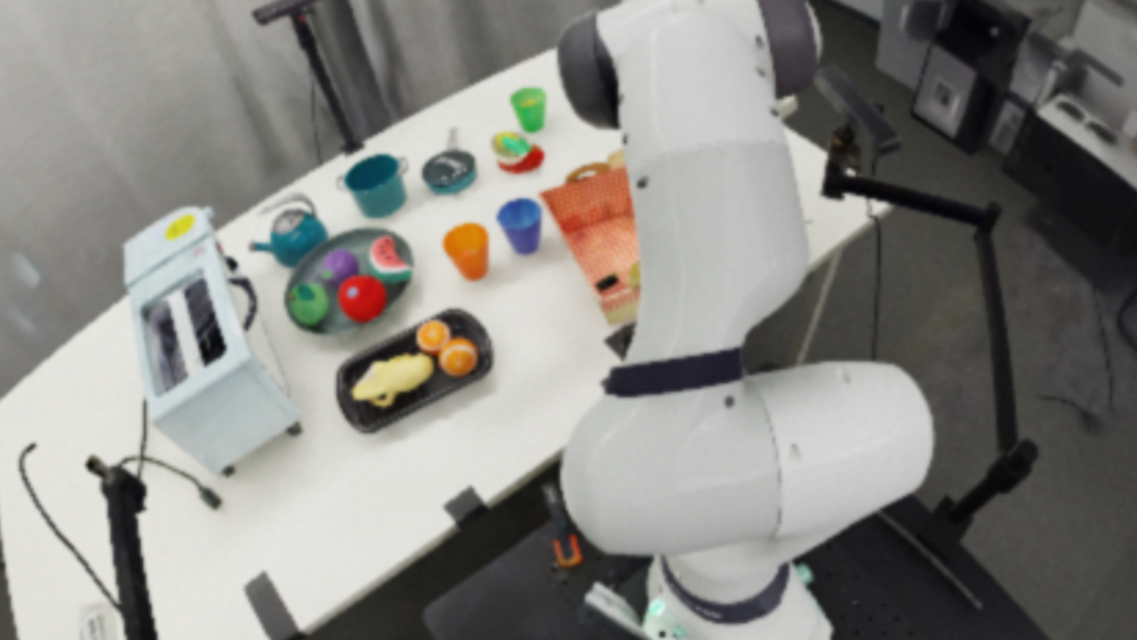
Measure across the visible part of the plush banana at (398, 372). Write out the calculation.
Physical size ≈ 11.6 cm
Opposite edges: (360, 399), (422, 356)
Apparent size = √((422 - 360)² + (399 - 356)²) = 75 px
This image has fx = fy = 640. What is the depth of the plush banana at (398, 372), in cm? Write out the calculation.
Distance = focal length · physical size / apparent size = 640 · 11.6 / 75 = 99.0 cm
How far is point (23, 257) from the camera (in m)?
1.26
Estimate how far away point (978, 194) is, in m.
2.17
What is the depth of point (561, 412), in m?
0.94
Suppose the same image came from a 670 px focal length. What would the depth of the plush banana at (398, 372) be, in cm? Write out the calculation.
Distance = focal length · physical size / apparent size = 670 · 11.6 / 75 = 103.6 cm
